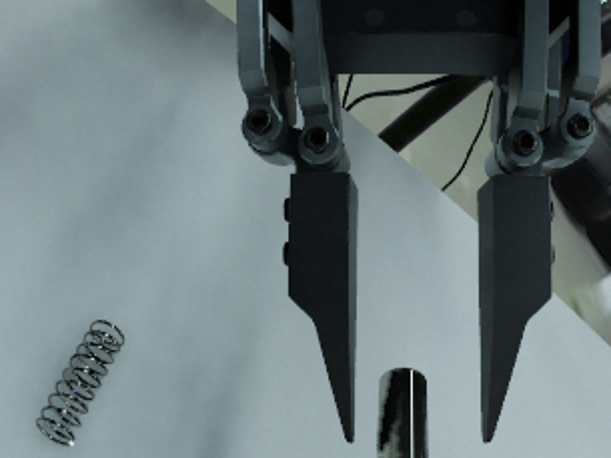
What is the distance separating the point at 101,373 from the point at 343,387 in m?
0.128

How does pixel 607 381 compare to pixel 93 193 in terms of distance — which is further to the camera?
pixel 607 381

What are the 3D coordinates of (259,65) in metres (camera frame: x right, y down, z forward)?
(-0.010, -0.034, 0.101)

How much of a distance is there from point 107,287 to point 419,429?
0.161 metres

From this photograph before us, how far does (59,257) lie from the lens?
207mm

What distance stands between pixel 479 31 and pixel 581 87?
0.025 metres

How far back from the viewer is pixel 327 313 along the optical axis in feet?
0.338

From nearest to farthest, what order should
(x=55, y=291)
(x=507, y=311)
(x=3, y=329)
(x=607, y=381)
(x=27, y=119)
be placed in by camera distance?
1. (x=507, y=311)
2. (x=3, y=329)
3. (x=55, y=291)
4. (x=27, y=119)
5. (x=607, y=381)

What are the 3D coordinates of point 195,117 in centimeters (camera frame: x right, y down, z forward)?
(-7.3, -7.3, 32.3)

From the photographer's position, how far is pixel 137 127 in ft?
0.930

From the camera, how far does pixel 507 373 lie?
9.8 centimetres

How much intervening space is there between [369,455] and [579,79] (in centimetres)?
22.4

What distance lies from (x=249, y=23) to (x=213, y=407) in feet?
0.549

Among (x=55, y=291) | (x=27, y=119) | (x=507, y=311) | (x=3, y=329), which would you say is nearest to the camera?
(x=507, y=311)

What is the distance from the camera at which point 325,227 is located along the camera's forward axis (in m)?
0.104

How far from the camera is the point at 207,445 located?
201 mm

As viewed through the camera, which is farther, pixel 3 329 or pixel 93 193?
pixel 93 193

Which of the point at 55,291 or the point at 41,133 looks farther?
the point at 41,133

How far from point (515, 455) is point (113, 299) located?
30.7 centimetres

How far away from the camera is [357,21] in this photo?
0.345 ft

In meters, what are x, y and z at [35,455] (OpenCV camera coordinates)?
(-0.101, 0.077, 0.154)

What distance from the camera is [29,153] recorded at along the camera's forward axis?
225mm

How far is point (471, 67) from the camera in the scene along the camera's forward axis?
118mm
